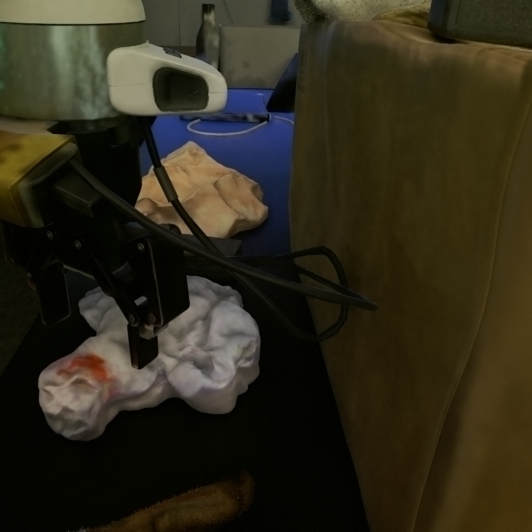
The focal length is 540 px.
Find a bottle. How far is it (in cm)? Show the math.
Location: (209, 44)
Endpoints: (197, 35), (219, 37)
Size in pixels = sqrt((219 - 197)**2 + (37 - 35)**2) = 22 px
Real size ~ 7.1 cm
Distance from the camera = focal length * real size / size in pixels = 540 * 7.1 / 22 = 174.3 cm
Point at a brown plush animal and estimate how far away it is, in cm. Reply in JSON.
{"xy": [216, 512], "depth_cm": 27.9}
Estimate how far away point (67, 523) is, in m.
0.320
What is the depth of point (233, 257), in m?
0.387
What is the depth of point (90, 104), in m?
0.280
